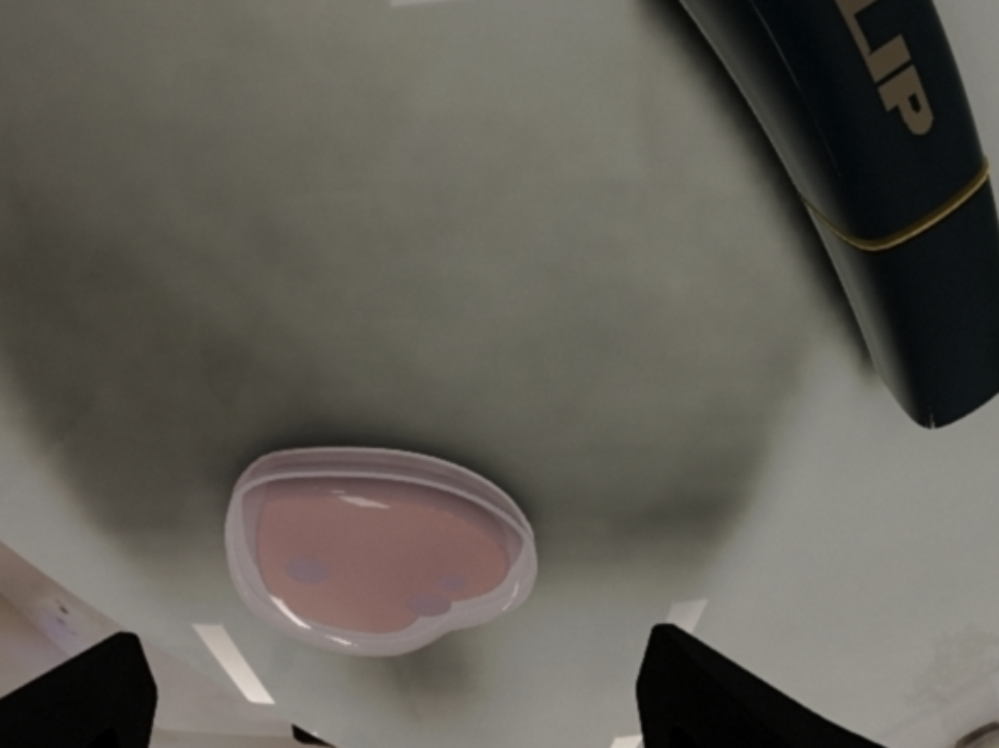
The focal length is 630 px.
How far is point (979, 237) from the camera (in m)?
0.05
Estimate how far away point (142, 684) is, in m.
0.08
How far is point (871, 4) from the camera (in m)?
0.03
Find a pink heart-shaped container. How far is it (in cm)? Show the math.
Position in the image: (309, 559)
Edges: (226, 551), (535, 551)
Size in the image = 535 - 226 = 309 px
Real size ≈ 5.0 cm
Depth = focal length · real size / size in the image = 630 · 5.0 / 309 = 10.2 cm
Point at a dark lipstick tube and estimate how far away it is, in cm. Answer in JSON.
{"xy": [904, 152], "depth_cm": 4.2}
